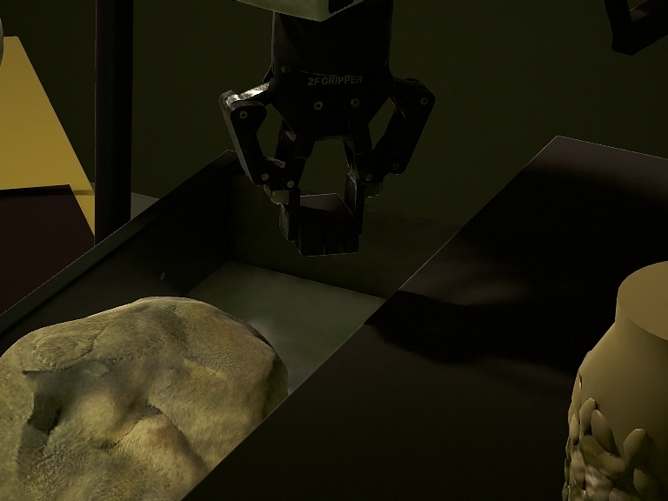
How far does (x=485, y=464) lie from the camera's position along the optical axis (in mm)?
1297

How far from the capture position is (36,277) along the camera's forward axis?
2.217m

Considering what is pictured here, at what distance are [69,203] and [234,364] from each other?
894mm

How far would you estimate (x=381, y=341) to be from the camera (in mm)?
1429

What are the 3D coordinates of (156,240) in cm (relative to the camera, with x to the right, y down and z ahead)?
(-13.5, -0.8, 170.5)

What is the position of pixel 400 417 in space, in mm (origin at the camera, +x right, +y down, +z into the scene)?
(40, 100, 1342)

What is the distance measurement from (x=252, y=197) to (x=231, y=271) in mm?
64

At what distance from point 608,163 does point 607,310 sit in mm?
250

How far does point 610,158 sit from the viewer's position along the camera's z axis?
5.620 ft

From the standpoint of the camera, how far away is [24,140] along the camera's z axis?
8.278 ft

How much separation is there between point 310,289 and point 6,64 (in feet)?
3.410

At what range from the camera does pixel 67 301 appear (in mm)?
1596

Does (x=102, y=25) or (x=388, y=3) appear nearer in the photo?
(x=388, y=3)

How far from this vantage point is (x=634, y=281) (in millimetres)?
1119

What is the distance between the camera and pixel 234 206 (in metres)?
1.812

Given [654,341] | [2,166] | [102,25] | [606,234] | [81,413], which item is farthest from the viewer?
[2,166]

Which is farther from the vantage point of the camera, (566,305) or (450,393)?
(566,305)
